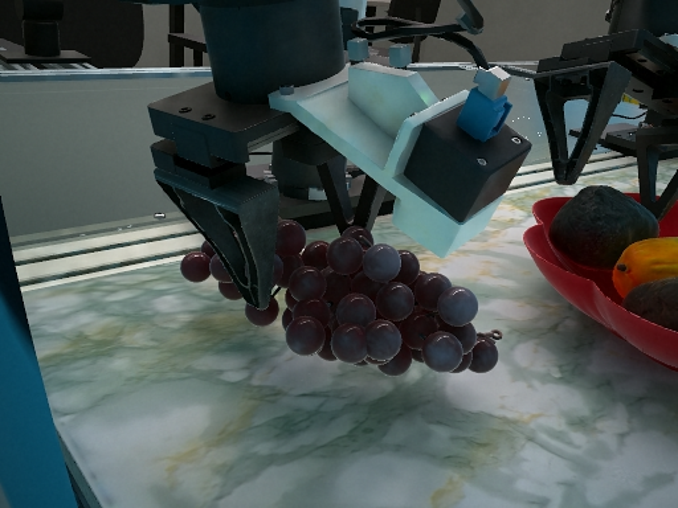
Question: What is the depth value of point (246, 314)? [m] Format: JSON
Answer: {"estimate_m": 0.349}

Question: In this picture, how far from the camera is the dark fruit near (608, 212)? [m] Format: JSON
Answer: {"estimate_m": 0.429}

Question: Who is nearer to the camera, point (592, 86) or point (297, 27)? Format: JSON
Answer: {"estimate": "point (297, 27)"}

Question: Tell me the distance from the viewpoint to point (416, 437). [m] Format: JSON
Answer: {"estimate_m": 0.313}

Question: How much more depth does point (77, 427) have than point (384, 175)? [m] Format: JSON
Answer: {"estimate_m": 0.053}

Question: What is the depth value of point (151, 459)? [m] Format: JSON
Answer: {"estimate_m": 0.283}

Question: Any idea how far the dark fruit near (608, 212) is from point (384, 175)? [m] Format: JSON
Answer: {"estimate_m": 0.242}

